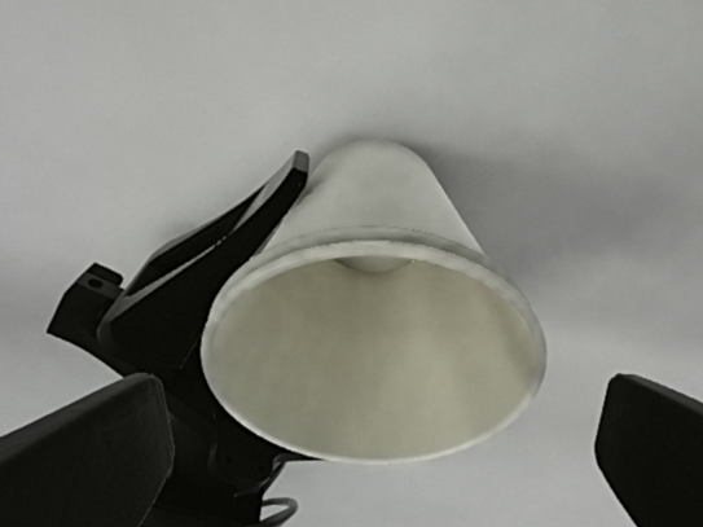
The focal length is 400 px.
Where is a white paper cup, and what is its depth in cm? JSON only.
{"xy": [284, 333], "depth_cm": 12.6}
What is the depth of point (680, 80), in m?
0.13
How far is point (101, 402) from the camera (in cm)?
6.6
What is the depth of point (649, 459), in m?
0.07
